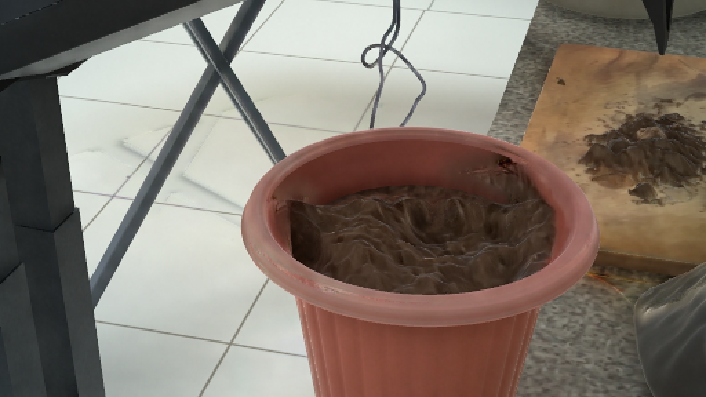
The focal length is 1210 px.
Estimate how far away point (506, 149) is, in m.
0.628
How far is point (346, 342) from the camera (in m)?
0.556
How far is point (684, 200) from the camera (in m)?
0.813
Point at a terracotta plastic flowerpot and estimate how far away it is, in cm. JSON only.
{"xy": [371, 338], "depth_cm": 54.6}
